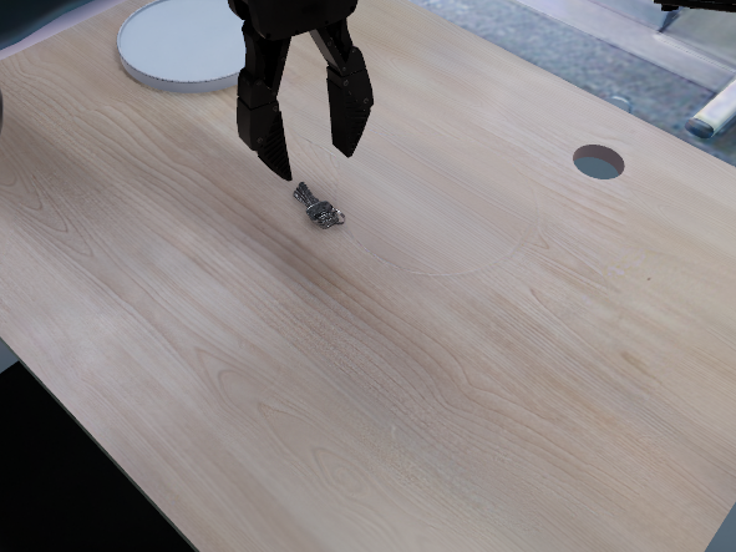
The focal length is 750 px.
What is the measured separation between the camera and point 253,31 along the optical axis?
533 millimetres

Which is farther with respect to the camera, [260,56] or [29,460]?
[29,460]

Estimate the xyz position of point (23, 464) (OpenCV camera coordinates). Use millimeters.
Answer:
(-387, 211, 833)

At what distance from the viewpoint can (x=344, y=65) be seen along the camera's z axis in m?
0.586

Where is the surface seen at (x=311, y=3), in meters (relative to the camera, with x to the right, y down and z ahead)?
(-0.039, -0.191, 0.524)

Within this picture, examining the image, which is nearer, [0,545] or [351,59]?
[351,59]

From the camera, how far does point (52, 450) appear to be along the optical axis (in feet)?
2.772

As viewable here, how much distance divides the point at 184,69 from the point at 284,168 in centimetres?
25.0

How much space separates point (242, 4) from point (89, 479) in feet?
1.819

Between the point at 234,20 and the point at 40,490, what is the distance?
0.565m

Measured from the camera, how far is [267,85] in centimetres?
56.7

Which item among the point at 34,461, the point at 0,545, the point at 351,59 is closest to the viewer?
the point at 351,59

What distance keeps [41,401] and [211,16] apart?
1.614ft

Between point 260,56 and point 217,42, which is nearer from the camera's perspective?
point 260,56

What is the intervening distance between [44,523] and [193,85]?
491mm

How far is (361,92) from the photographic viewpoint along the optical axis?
2.006ft

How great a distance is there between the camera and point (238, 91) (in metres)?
0.575

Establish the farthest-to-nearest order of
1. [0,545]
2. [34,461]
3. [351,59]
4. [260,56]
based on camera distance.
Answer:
1. [34,461]
2. [0,545]
3. [351,59]
4. [260,56]

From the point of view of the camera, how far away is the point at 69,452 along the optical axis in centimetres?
84.4

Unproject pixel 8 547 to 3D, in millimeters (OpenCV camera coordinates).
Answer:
(-376, 283, 775)

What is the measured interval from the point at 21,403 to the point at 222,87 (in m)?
0.443

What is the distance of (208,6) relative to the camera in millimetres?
862

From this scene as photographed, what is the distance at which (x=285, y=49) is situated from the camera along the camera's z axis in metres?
0.550
